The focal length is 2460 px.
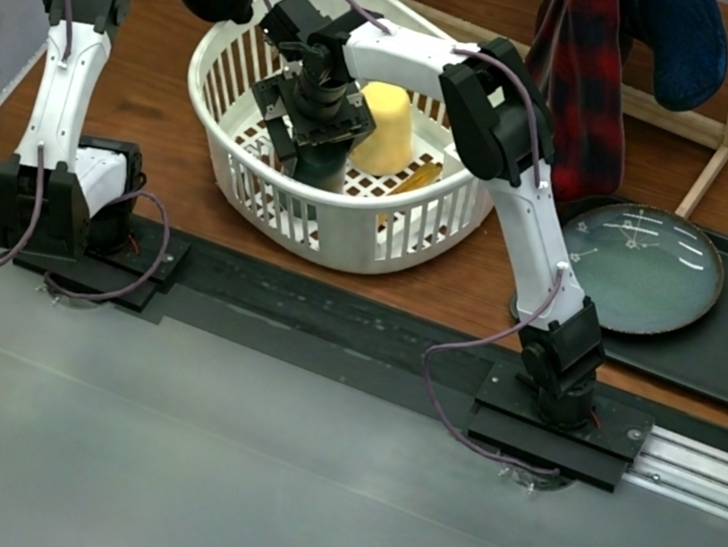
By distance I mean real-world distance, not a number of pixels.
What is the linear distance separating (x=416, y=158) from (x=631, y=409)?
1.619 ft

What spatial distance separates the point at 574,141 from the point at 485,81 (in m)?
0.33

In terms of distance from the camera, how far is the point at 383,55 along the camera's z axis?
8.856ft

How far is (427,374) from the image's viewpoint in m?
2.75

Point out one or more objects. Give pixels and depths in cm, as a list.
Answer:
- white dish drainer (341, 242): 294.9 cm
- clothes rack (717, 136): 314.0 cm

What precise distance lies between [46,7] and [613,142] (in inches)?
26.71

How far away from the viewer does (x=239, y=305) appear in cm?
296.4

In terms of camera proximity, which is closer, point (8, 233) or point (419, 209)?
point (8, 233)

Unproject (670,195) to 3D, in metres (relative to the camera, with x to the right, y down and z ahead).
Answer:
(0.387, -0.098, 3.111)

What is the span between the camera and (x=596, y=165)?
2889 millimetres

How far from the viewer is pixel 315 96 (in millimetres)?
2849

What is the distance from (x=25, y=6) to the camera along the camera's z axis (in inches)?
128.93

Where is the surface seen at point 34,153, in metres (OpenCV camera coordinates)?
(-0.354, -0.129, 2.633)

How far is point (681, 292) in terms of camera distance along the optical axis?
298.5 centimetres

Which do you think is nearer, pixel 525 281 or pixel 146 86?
pixel 525 281

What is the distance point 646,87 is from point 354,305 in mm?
549

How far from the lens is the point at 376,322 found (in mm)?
2949

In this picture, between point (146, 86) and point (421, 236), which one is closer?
point (421, 236)
